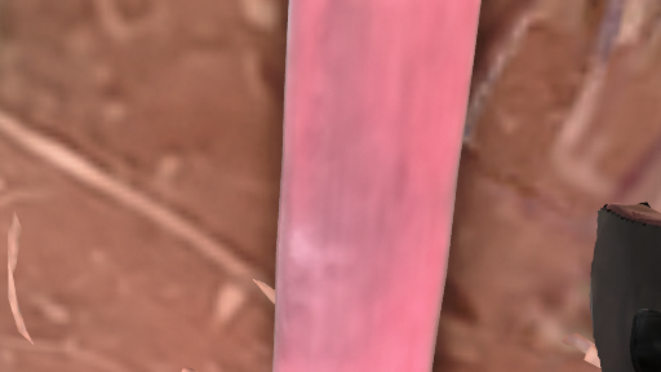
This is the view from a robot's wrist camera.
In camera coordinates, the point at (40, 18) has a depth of one hundred seventy-seven millimetres.
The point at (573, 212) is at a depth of one hundred ninety-one millimetres.
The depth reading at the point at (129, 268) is one hundred ninety-nine millimetres.
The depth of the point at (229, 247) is one hundred ninety-eight millimetres.
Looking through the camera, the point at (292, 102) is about one hundred seventy-three millimetres away.
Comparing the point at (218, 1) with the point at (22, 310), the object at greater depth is the point at (22, 310).
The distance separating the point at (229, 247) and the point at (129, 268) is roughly twenty-seven millimetres.
